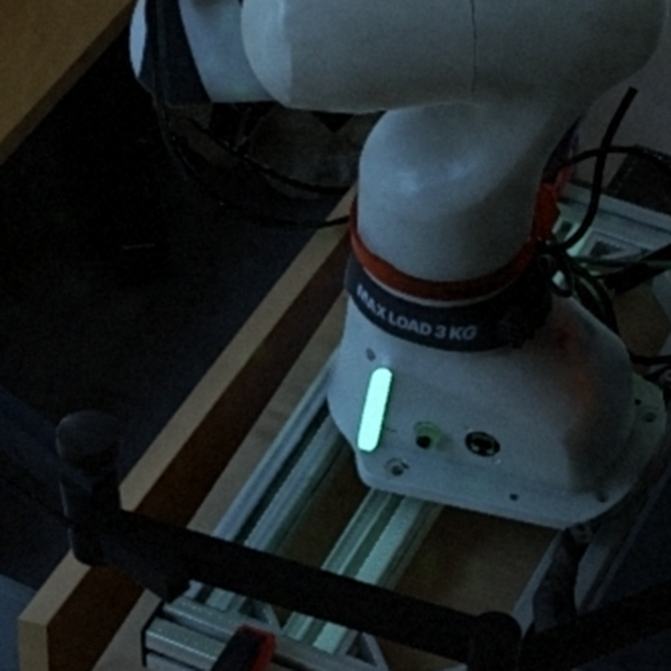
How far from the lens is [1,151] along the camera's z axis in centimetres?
232.3

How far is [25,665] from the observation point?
2108 mm

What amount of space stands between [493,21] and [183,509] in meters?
0.538

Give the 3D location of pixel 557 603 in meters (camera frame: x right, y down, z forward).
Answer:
(0.137, 0.166, 1.956)

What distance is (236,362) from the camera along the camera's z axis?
2.235m

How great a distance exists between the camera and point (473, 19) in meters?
1.832

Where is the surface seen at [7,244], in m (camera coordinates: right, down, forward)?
(-0.269, -0.075, 2.576)

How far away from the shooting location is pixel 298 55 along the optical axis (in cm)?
182.6

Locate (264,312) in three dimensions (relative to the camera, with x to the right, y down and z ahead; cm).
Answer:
(-5.1, -1.7, 227.4)

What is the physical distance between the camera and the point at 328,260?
7.593 feet

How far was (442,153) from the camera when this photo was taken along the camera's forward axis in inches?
75.91

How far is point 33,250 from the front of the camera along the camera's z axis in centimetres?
257.3

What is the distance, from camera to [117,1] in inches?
95.77
